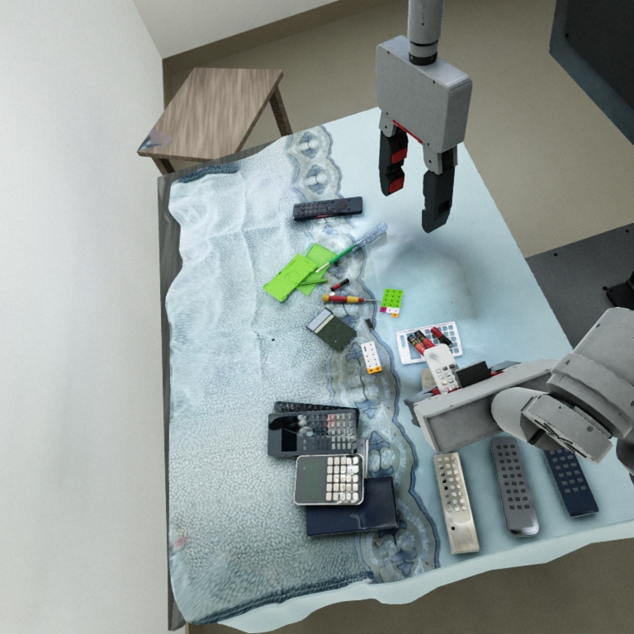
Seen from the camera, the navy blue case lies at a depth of 847mm.
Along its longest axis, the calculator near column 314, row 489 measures 118mm.
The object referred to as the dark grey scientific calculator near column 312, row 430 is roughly 161mm long.
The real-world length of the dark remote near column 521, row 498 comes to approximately 154mm.
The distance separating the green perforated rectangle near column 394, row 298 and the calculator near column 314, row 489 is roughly 408mm.
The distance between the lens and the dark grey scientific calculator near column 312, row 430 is 929mm.
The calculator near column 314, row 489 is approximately 83mm in width.
